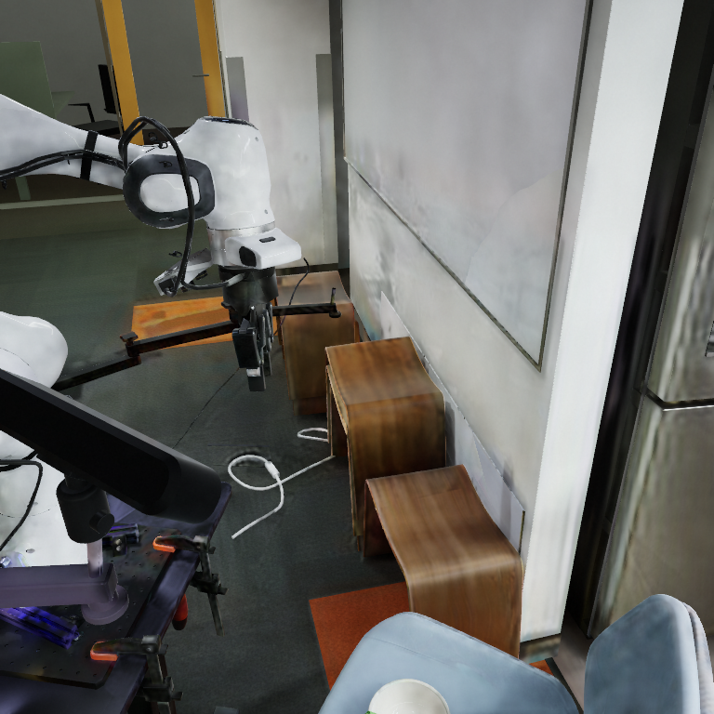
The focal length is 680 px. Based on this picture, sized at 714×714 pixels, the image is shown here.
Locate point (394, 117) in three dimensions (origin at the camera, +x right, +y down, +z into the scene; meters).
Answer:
(0.140, -0.890, 2.536)

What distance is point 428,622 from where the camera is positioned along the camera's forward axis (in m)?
1.244

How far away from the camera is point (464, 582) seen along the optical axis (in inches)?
67.25

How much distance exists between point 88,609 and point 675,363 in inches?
51.94

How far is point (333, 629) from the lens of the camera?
2.024 m

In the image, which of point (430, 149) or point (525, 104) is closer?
point (525, 104)

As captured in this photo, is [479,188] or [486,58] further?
[479,188]

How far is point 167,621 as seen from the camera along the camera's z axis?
105.8 cm

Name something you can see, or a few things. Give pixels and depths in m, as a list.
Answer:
- wooden stool (477, 600): 1.735 m

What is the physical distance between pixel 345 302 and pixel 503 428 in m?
1.284

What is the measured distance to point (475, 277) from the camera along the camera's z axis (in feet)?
6.167

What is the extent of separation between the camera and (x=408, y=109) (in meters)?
2.346

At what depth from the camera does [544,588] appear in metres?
1.784

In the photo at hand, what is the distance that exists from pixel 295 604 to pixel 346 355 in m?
0.841

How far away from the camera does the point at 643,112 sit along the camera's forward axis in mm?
1227

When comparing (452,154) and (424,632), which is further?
(452,154)

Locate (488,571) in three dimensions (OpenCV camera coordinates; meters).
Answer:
(0.332, 0.540, 1.720)

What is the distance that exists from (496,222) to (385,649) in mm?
1021
